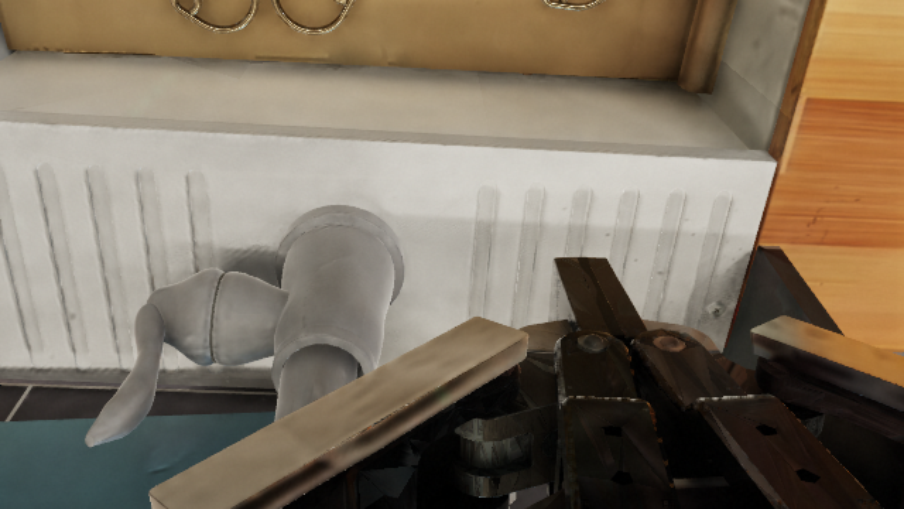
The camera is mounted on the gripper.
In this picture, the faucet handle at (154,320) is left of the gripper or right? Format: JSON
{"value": "left"}
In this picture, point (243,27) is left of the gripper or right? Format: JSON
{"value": "left"}
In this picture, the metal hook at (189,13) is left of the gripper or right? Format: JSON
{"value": "left"}
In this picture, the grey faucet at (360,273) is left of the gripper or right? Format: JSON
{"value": "left"}
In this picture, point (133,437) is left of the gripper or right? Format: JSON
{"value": "left"}
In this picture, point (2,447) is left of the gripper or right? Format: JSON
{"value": "left"}
